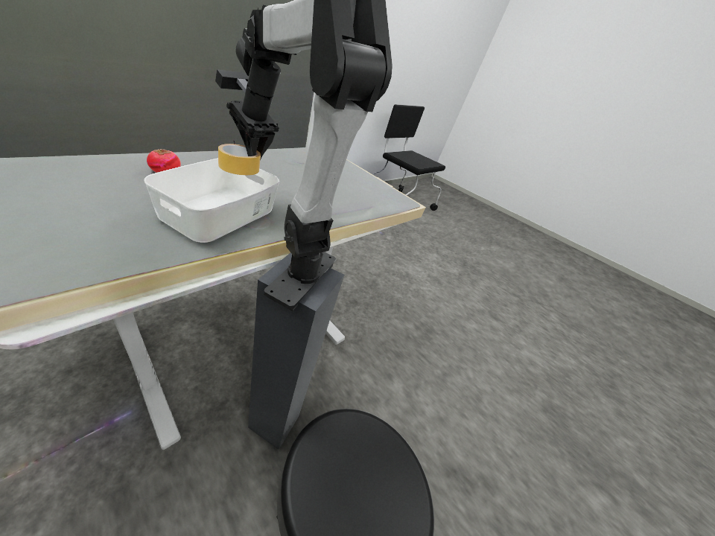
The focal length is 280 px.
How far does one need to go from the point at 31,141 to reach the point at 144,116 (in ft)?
1.567

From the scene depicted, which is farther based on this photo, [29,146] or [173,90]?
[173,90]

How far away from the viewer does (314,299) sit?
0.562 metres

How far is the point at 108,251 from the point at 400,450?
982mm

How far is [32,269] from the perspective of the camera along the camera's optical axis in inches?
16.07

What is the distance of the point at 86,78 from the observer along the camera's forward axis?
1041 millimetres

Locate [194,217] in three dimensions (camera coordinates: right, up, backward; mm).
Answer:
(-347, 106, -534)

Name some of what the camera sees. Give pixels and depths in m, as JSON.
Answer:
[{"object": "white container", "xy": [210, 204], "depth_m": 0.711}, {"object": "yellow tape", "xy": [235, 160], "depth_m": 0.582}]

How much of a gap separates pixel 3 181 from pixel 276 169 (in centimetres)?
73.1

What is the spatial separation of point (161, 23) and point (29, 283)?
4.584 ft

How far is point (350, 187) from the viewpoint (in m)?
1.053

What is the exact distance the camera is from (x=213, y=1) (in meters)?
1.229

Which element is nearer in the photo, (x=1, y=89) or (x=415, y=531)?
(x=415, y=531)

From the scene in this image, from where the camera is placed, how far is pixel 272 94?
562 mm

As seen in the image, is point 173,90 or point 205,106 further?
point 205,106

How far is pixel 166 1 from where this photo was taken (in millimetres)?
1107

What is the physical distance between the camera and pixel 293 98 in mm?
1808

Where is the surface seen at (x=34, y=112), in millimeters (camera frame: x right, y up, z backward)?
(-1376, 663, -976)
